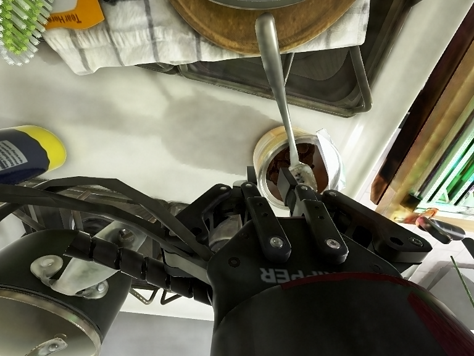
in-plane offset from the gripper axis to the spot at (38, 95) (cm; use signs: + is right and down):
-25.7, -7.3
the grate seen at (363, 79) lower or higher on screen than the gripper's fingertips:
higher
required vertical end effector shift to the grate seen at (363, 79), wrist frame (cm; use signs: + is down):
-8.7
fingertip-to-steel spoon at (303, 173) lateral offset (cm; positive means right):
4.5
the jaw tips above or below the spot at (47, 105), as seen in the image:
below
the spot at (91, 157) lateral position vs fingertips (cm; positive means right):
-22.5
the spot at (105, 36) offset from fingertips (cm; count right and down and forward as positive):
-14.1, -11.8, 3.1
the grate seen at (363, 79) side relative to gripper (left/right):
right
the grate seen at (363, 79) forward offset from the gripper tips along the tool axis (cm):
3.4
